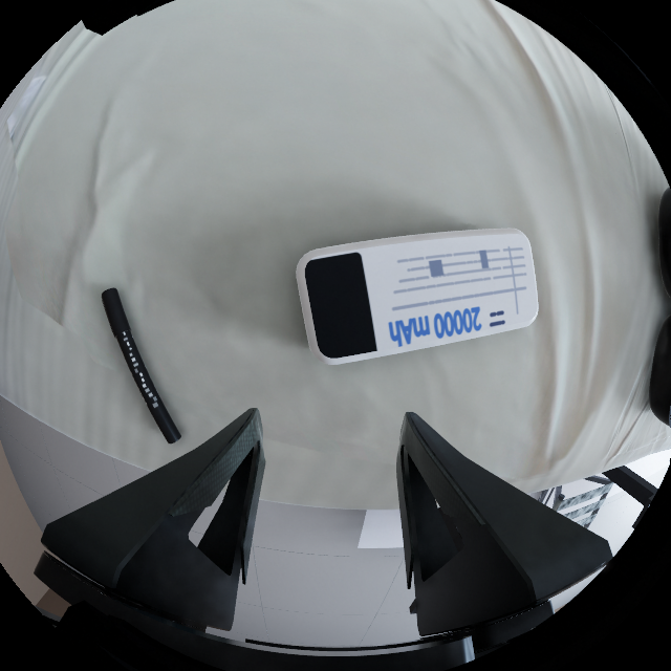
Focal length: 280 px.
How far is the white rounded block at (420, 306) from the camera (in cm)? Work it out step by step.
Actual size ≈ 6.5 cm
Opposite edges: (408, 235), (428, 347)
Apparent size = √((428 − 408)² + (347 − 235)²) = 114 px
Distance = focal length × actual size / apparent size = 280 × 6.5 / 114 = 16.0 cm
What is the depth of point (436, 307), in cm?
15.1
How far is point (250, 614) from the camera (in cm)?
94.6
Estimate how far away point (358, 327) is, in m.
0.152
